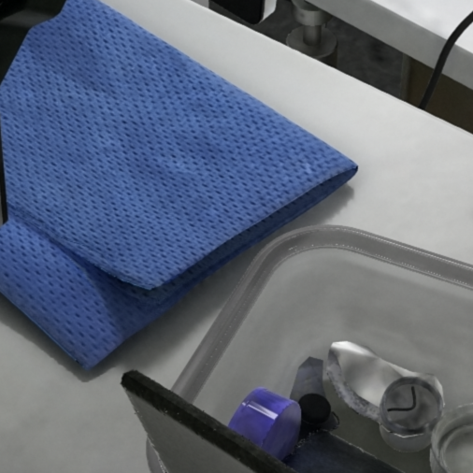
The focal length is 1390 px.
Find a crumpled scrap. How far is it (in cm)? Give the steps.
Location: (377, 379)
Opposite edges: (329, 377), (438, 421)
Apparent size = √((438 - 329)² + (421 - 377)²) = 118 px
True size ≈ 3.7 cm
Distance = focal length · true size / apparent size = 1390 · 3.7 / 118 = 43.6 cm
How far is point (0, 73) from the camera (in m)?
0.261
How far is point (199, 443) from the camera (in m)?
0.310
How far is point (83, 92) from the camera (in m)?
0.564
